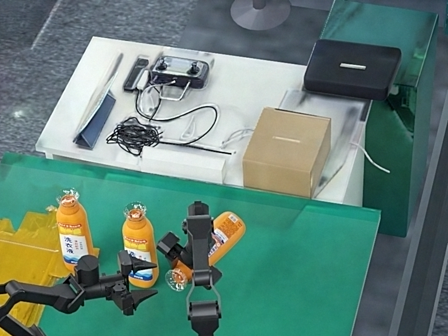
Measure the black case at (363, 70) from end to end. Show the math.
Physical size ≈ 28.3 cm
Endpoints: (308, 62), (396, 75)
Size in the image = √((396 - 308)² + (75 - 62)²) = 89 px
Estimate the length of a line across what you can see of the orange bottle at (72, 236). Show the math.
Physical size ≈ 8.5 cm
Endpoints: (60, 239), (89, 233)
Size in the image = √((89 - 60)² + (239 - 233)²) = 30 px
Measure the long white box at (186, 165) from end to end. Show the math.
Physical size ≈ 26.9 cm
Endpoints: (139, 157), (226, 172)
Size in the image = √((226 - 139)² + (172 - 157)²) = 88 px
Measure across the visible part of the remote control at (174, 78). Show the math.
Physical size ≈ 18.6 cm
Endpoints: (151, 75), (207, 83)
Size in the image = √((207 - 151)² + (83 - 75)²) = 57 px
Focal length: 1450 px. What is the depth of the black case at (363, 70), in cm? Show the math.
Distance = focal length · physical size / size in the image = 1450 · 28.3 / 89 = 461.1 cm
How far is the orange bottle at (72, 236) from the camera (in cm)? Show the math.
Distance = focal length · physical size / size in the image = 1450 · 8.5 / 30 = 410.8 cm
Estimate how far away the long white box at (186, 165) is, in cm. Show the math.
Distance = focal length · physical size / size in the image = 1450 · 26.9 / 88 = 443.2 cm
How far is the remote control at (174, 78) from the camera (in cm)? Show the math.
Distance = focal length · physical size / size in the image = 1450 · 18.6 / 57 = 473.2 cm
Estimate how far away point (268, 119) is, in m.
4.406
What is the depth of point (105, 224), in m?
4.313
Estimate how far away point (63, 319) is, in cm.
407.4
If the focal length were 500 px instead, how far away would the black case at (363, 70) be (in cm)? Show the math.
Distance = focal length · physical size / size in the image = 500 · 28.3 / 89 = 159.0 cm
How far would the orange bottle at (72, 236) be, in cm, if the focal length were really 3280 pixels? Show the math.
Distance = focal length · physical size / size in the image = 3280 · 8.5 / 30 = 929.3 cm
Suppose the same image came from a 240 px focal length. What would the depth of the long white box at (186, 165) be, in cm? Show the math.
Distance = focal length · physical size / size in the image = 240 · 26.9 / 88 = 73.4 cm
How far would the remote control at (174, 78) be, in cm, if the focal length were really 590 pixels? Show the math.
Distance = focal length · physical size / size in the image = 590 · 18.6 / 57 = 192.5 cm
